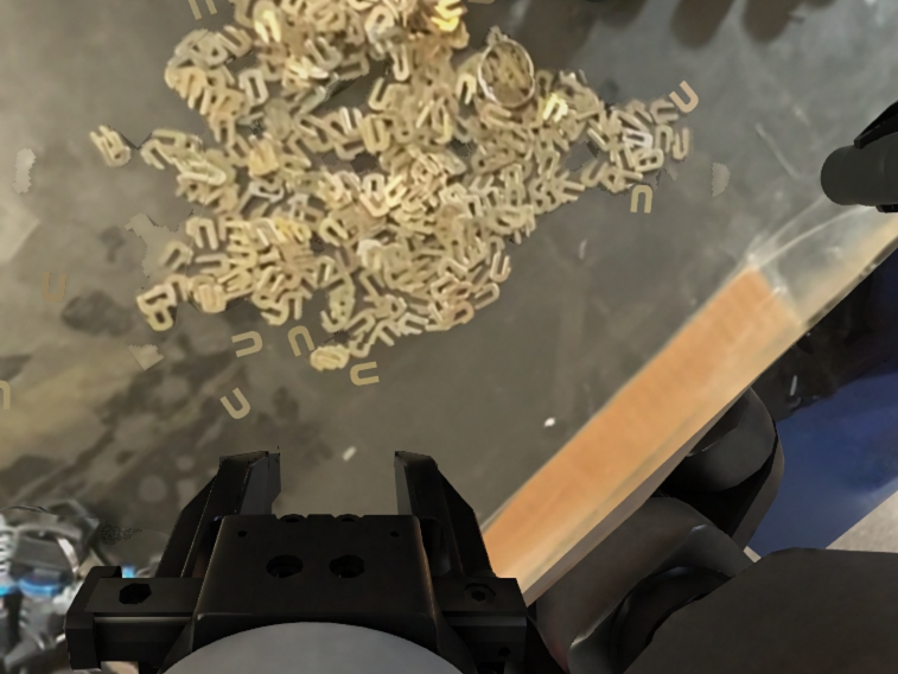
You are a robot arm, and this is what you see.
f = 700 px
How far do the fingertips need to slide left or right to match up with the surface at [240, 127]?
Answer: left: 35 mm
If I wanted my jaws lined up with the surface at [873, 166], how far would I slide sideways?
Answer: right: 192 mm
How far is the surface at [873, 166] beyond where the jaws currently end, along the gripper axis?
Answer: 70 mm
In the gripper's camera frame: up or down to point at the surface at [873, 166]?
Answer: up
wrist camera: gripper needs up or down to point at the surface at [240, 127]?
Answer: up
